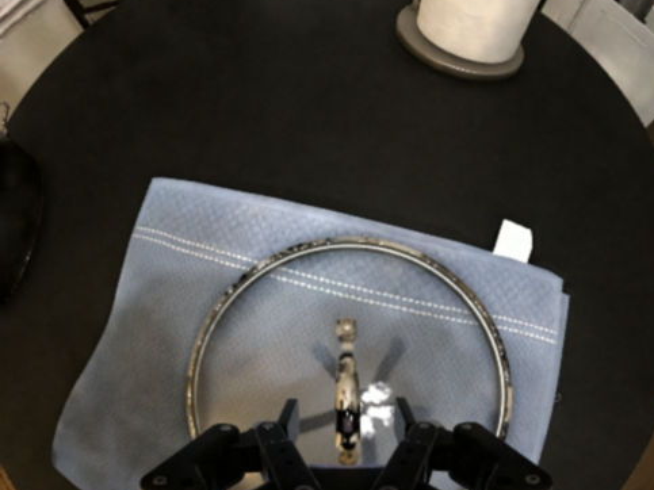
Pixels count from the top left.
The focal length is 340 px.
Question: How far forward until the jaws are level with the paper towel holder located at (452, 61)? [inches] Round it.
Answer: 5in.

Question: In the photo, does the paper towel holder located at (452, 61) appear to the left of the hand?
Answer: No.

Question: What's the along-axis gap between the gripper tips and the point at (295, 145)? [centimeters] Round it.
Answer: 12cm.

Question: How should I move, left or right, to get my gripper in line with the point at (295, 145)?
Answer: Left.

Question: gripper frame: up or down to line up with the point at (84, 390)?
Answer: Down.

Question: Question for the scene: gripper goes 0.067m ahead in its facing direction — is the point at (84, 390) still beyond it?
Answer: No.

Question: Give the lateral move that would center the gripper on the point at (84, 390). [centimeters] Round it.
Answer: Left: 24cm.

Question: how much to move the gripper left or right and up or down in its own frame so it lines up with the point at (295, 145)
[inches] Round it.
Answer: Left: 2in and up: 8in.

